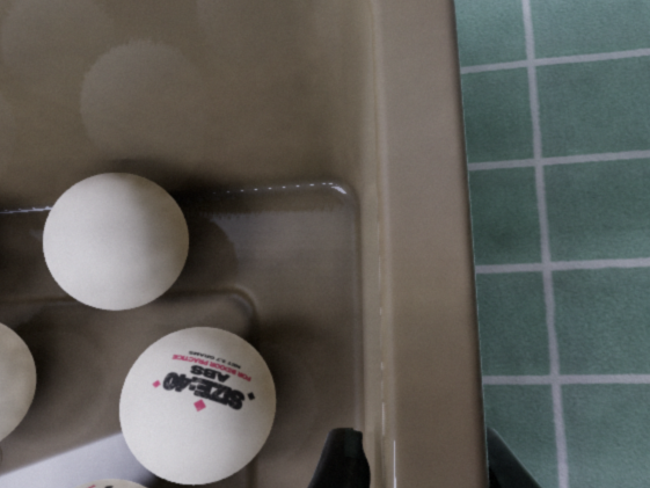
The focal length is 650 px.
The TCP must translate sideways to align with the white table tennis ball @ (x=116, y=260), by 7.4 cm to the left.
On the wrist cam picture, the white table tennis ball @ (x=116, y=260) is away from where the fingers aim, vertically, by 1.4 cm up.
